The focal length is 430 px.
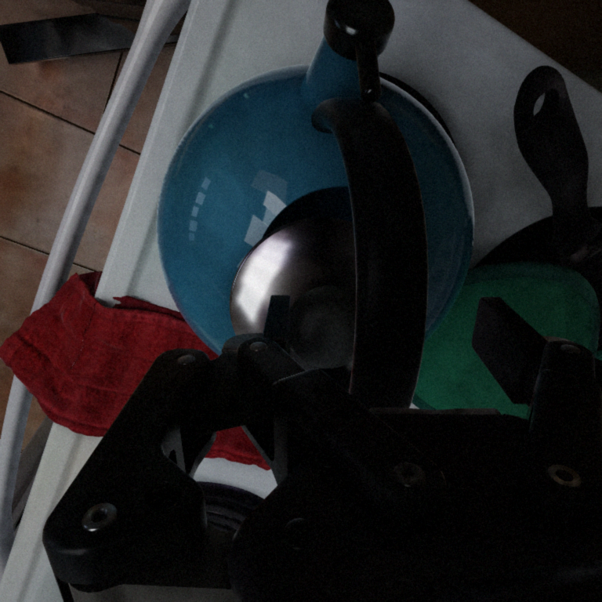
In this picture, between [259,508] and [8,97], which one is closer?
[259,508]

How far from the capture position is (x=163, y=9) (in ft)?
1.036

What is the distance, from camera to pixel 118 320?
1.074 feet

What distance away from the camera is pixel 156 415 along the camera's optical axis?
0.295 feet

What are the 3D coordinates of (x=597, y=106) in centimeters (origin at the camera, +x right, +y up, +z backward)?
(22.1, 14.4, -31.8)

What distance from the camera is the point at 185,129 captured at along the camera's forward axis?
0.290m

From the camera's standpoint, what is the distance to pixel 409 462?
73 millimetres

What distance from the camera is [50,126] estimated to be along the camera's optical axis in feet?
3.533

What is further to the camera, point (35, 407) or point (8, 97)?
point (35, 407)

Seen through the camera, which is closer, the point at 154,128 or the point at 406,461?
the point at 406,461

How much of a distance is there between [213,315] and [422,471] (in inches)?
7.04

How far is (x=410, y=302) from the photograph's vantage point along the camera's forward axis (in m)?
0.138

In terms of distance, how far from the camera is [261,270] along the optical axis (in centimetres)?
20.5

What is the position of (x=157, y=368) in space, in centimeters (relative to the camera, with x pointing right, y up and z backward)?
(-3.6, -1.7, -10.6)

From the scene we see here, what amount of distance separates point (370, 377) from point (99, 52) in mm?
1063

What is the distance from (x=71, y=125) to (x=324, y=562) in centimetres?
126.9

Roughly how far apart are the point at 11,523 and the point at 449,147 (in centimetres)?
61.8

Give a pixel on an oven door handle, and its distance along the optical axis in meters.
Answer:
(116, 125), 0.347 meters
